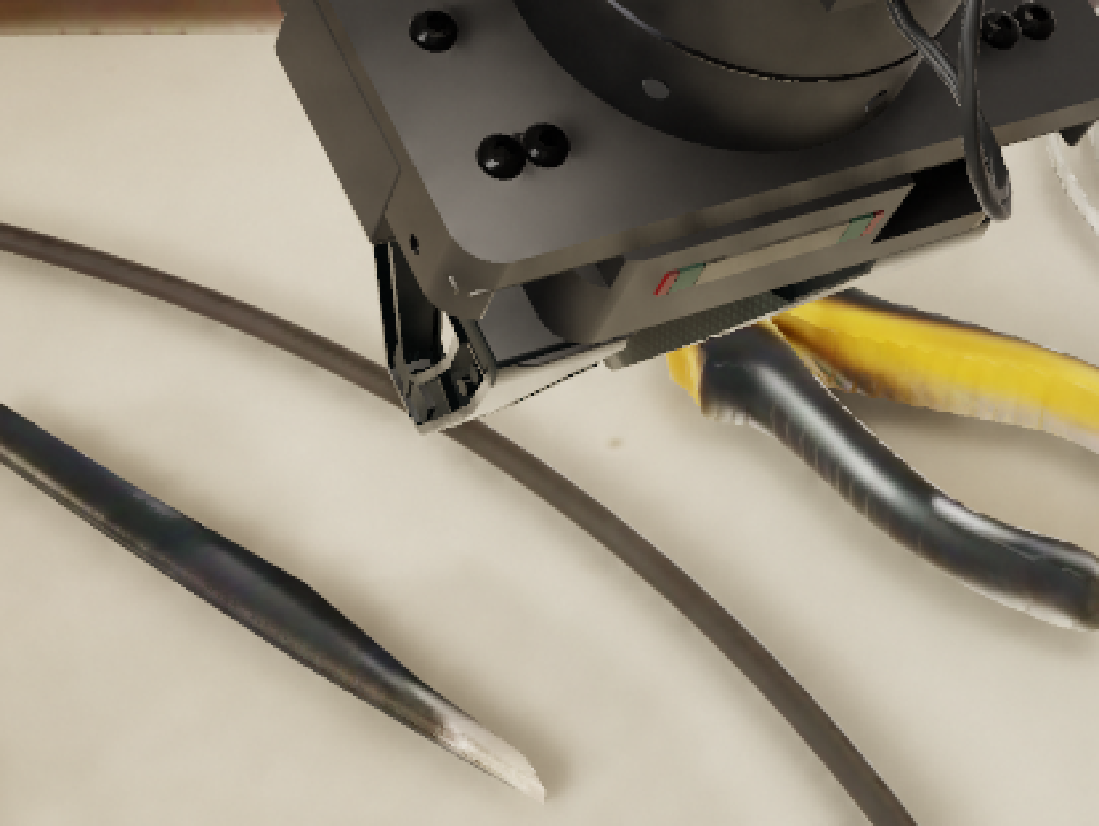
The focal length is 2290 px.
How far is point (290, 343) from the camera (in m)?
0.450
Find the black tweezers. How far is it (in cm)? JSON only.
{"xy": [205, 567], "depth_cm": 39.9}
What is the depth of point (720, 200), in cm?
27.1
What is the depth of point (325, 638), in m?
0.385
